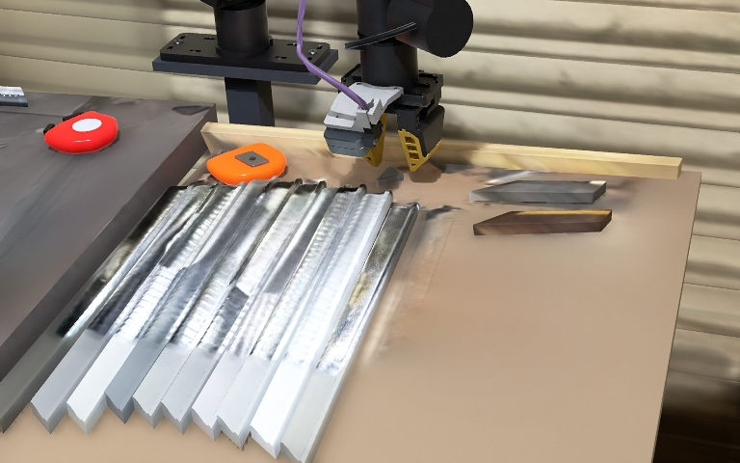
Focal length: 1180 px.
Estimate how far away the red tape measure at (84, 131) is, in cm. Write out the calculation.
Actual size ≈ 7.7 cm
Edge pixels: (44, 137), (117, 127)
Apparent size = √((117 − 44)² + (137 − 127)²) = 74 px
Distance from the camera = focal length × actual size ÷ apparent size = 1180 × 7.7 ÷ 74 = 122.8 cm
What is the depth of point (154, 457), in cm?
88.3
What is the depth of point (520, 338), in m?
0.99
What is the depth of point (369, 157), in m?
1.23
